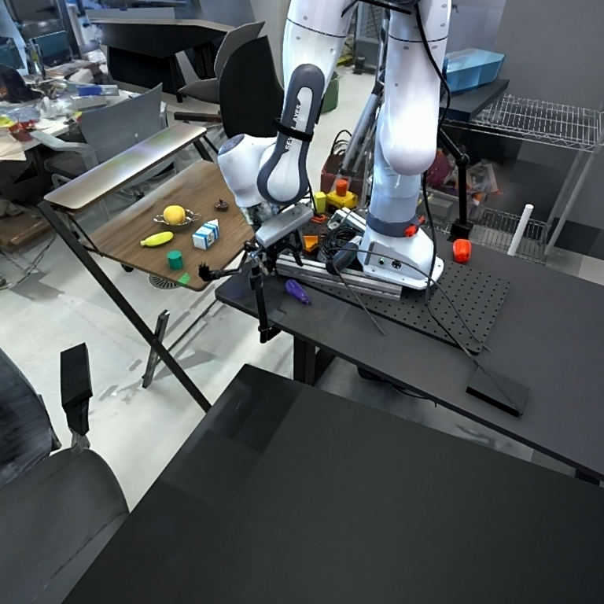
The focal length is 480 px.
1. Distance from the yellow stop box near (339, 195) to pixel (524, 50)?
138 cm
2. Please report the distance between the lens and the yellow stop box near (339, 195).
149 cm
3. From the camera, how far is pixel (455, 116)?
194 cm
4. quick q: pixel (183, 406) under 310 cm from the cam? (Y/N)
Y
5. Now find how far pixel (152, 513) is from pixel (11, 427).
47 cm
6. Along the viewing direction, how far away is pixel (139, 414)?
179 cm
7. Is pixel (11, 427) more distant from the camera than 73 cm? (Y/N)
Y
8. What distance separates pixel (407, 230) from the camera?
112 cm
